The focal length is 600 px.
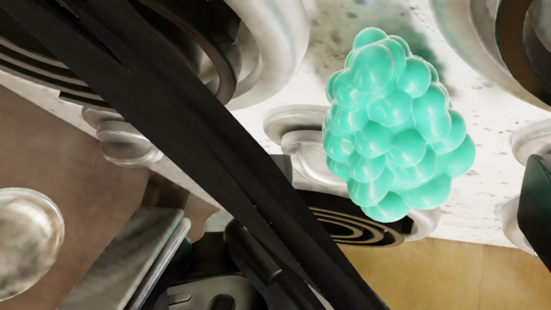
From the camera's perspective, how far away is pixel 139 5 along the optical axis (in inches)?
5.60

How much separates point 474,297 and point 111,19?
36.4cm

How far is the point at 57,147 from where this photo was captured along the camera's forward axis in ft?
1.003

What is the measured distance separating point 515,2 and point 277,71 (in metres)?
0.079

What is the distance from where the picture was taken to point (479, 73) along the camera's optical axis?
14.5 cm

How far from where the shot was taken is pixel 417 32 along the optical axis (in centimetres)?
15.5

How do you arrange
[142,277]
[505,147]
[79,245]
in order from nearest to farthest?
[142,277]
[505,147]
[79,245]

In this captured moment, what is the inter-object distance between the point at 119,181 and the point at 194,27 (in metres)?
0.225

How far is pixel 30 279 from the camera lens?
21.8cm

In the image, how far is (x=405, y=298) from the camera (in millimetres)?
382

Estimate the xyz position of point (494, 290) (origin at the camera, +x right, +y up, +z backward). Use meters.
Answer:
(0.132, -0.082, -0.363)

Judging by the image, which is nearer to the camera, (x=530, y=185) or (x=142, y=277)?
(x=142, y=277)

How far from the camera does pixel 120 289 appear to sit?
93 mm

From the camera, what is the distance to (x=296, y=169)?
228 millimetres

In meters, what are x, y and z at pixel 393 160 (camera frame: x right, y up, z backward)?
(0.030, -0.001, -0.152)

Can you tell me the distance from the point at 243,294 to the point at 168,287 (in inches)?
0.66

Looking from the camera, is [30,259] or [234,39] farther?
[30,259]

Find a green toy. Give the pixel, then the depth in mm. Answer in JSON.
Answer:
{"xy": [385, 149], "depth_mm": 149}
